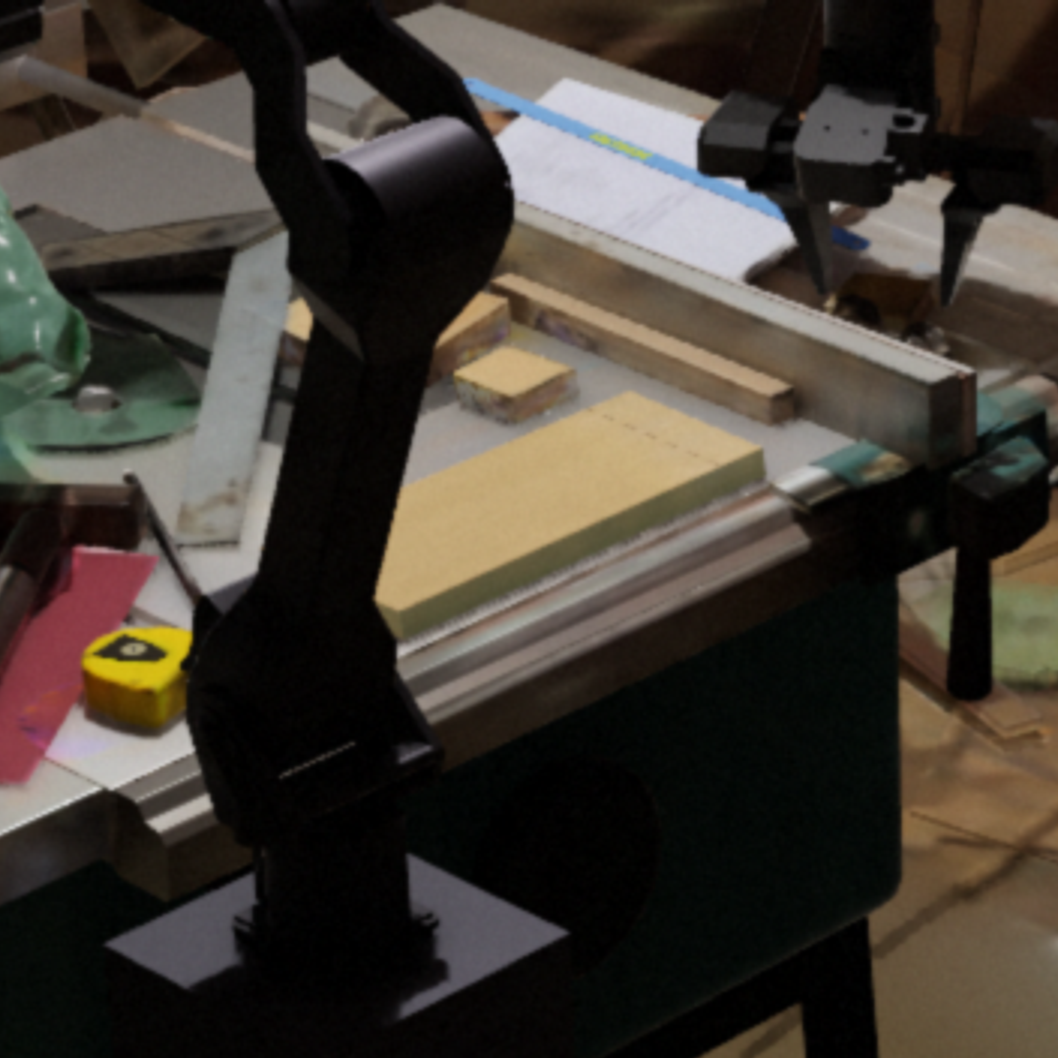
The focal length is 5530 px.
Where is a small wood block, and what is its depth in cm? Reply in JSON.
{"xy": [500, 383], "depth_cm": 280.8}
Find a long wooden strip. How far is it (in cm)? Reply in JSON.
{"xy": [521, 293], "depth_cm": 290.4}
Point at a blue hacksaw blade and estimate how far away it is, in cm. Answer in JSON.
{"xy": [722, 184], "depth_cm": 303.2}
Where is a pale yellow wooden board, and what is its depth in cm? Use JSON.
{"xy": [440, 533], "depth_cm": 265.5}
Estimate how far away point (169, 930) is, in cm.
236.0
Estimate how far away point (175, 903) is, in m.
2.604
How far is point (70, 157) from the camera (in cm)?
312.4
